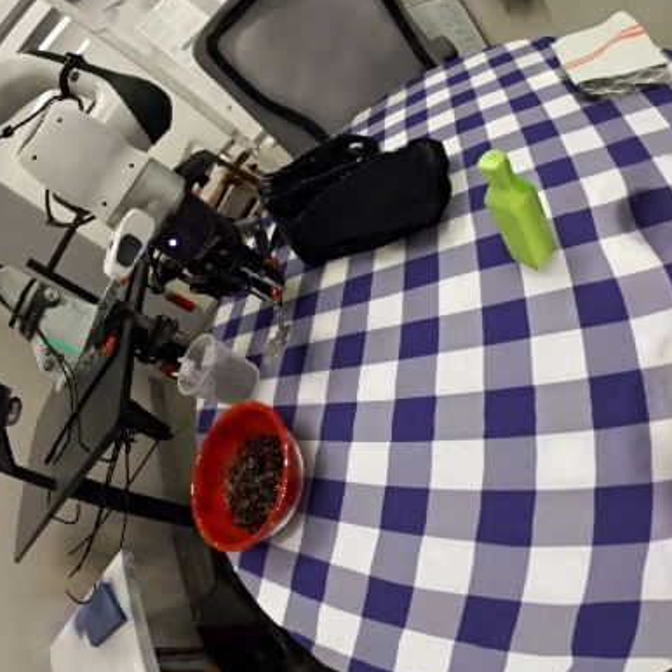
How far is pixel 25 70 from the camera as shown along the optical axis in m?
0.25

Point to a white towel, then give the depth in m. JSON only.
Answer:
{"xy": [608, 60], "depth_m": 0.279}

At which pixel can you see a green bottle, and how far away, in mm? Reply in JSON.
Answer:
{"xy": [524, 218], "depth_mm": 250}

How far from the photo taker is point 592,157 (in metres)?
0.29

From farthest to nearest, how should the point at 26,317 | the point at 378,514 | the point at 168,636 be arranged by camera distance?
the point at 168,636
the point at 26,317
the point at 378,514

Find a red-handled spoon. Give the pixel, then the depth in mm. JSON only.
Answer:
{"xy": [275, 343], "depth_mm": 419}

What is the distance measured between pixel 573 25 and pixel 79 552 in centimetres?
285.1

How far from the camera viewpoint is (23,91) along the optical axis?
0.27 m

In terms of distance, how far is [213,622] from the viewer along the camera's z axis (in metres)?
0.80

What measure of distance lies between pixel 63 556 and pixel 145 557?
0.39 m

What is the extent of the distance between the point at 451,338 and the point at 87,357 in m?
0.60

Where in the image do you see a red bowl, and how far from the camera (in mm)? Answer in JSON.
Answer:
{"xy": [215, 535], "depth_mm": 339}

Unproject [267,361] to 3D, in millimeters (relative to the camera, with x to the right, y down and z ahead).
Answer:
(-73, 27, 387)

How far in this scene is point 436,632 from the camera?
212 millimetres

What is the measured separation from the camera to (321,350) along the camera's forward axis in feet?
1.44

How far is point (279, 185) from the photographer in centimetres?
48.6

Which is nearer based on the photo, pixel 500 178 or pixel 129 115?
pixel 500 178

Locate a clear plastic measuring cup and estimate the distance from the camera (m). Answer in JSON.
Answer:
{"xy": [220, 364], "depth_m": 0.427}

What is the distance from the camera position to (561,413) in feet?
0.78

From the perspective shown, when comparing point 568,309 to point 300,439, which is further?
point 300,439

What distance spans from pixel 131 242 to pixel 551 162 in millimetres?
444

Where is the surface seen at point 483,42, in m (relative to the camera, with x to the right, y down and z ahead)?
(0.745, -1.419, 1.315)
